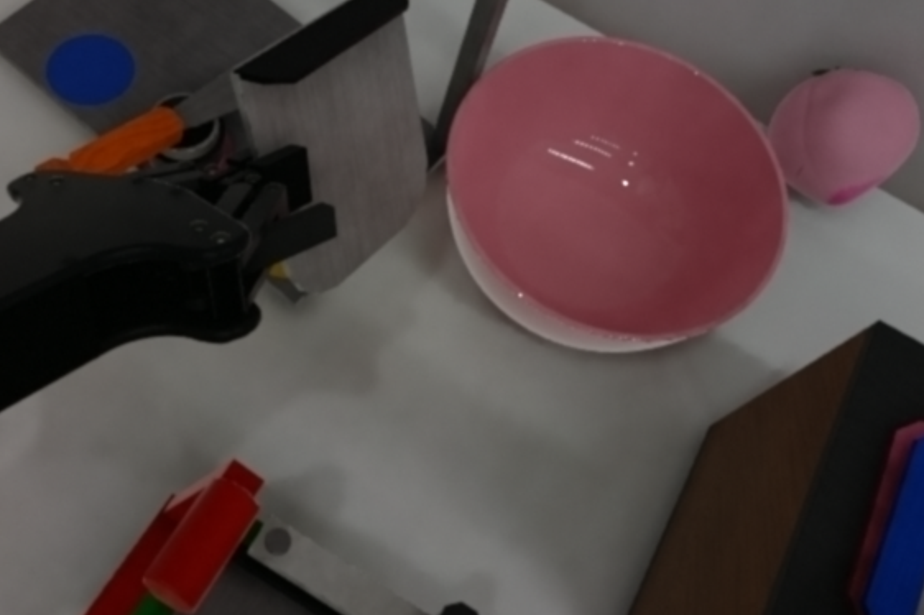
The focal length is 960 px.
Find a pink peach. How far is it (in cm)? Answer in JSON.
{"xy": [837, 109], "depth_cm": 45.6}
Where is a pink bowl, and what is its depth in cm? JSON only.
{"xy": [577, 166], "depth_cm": 48.3}
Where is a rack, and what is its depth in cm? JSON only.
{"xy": [186, 20], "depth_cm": 50.4}
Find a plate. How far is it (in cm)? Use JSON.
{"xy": [364, 99], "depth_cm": 31.8}
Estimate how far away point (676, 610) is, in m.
0.35
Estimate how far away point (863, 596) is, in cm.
27.4
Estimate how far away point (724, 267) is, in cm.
43.7
